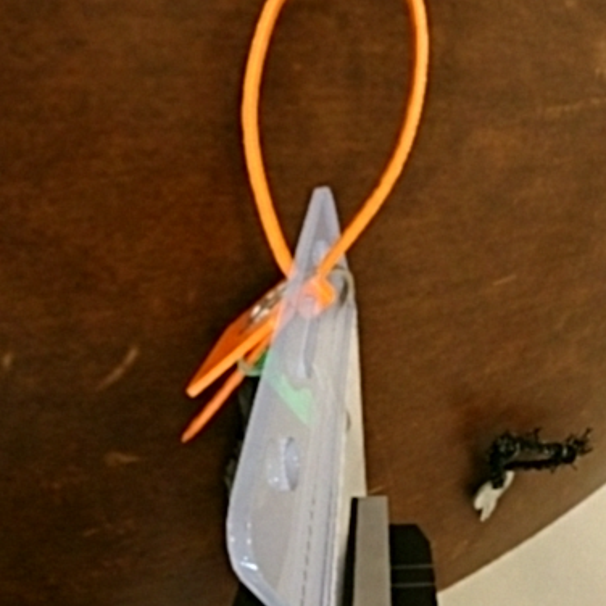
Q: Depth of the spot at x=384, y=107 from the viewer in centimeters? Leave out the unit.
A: 9.0
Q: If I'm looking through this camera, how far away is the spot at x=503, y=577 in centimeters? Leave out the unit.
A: 113.5
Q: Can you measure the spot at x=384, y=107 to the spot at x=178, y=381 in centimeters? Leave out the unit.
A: 6.9
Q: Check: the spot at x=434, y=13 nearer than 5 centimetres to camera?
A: No
